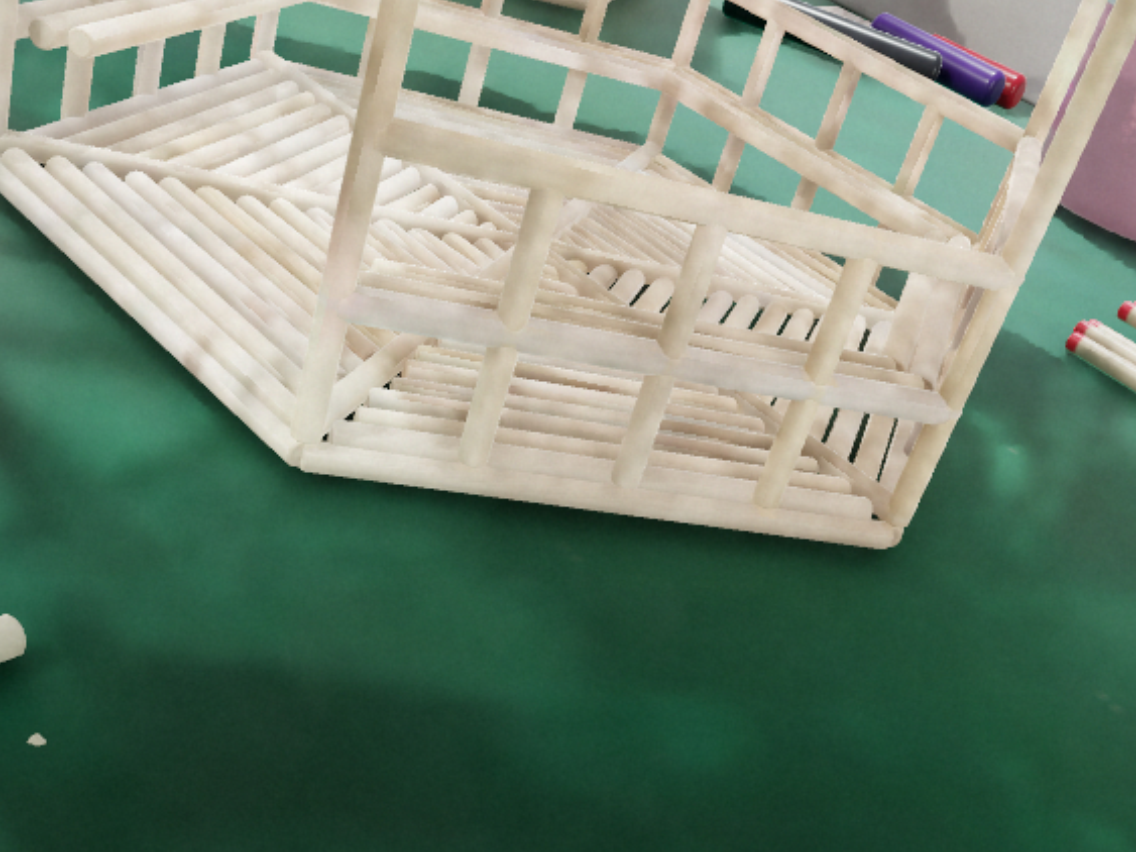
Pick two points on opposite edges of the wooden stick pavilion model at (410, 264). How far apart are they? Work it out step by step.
True size ≈ 13.9 cm
Edges: (75, 264), (1031, 264)
Size in pixels = 1031 - 75 = 956 px
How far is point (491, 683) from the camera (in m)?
0.175
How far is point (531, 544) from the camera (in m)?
0.204
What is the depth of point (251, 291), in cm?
22.2
